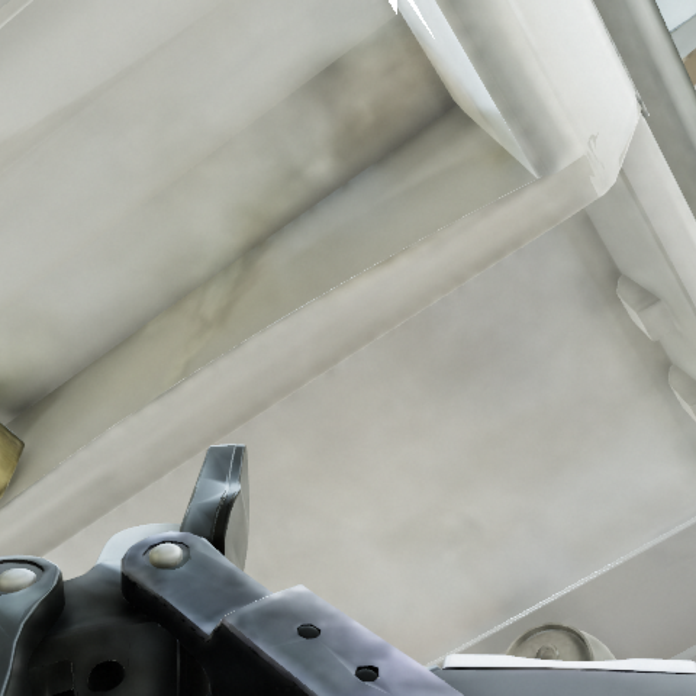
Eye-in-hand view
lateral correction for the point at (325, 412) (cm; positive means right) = -2.6
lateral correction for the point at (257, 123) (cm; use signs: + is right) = -5.7
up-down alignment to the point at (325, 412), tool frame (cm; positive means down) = +8.4
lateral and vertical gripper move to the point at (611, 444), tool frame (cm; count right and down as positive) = +13.1, +11.0
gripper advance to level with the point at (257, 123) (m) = 0.219
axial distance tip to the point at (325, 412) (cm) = 25.1
